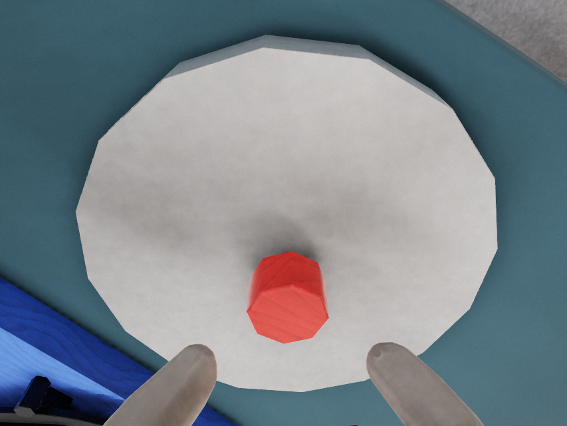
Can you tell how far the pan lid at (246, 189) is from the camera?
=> roughly 14.6 centimeters
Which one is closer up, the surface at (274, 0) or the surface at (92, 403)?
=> the surface at (274, 0)
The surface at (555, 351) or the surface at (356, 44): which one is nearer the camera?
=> the surface at (356, 44)
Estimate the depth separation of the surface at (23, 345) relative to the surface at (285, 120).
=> roughly 5.6 centimeters
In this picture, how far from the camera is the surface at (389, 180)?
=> roughly 14.4 centimeters
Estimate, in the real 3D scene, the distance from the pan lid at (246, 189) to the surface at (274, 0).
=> roughly 6.2 centimeters
